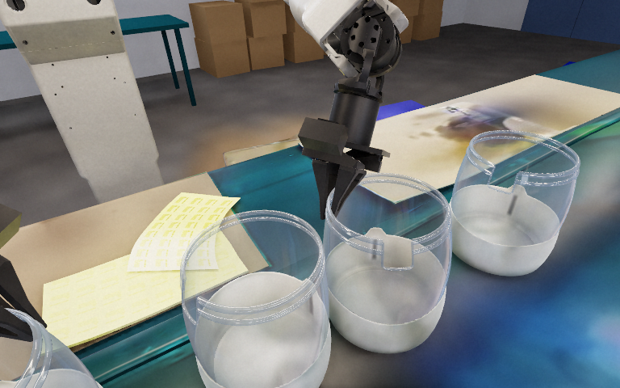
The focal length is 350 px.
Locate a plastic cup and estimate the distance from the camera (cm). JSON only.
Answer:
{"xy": [270, 259], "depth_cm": 46.7}

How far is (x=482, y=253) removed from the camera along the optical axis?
539mm

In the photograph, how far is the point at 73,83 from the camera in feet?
2.434

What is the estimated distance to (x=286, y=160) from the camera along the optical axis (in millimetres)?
888

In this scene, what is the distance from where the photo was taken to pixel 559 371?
42.7cm

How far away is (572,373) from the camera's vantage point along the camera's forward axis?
42.5 cm

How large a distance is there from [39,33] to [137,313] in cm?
54.9

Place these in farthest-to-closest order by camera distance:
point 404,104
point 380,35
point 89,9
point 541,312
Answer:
point 404,104, point 89,9, point 541,312, point 380,35

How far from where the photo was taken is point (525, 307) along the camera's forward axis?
505mm

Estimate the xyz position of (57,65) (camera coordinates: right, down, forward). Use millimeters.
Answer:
(-518, -264, 713)

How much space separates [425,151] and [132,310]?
2.395 feet

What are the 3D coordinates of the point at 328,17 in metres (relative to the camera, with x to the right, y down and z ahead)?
(0.024, -0.226, 0.446)

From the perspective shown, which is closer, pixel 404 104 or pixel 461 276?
pixel 461 276

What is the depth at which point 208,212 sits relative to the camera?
2.294ft

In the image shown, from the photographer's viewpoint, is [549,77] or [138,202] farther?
[549,77]

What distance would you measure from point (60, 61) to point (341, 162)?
673 millimetres

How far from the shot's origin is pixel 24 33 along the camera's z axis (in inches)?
24.80

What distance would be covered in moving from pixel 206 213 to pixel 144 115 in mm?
337
